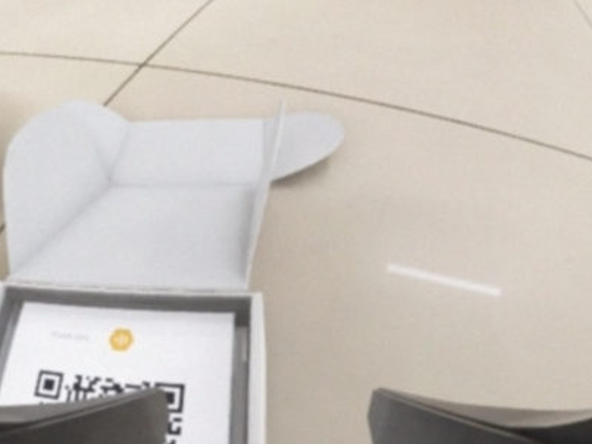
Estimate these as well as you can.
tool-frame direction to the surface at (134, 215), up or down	Down
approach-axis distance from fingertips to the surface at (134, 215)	16.2cm
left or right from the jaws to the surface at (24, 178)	Left
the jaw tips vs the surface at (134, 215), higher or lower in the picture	Lower
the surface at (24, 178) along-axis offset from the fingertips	12.3cm
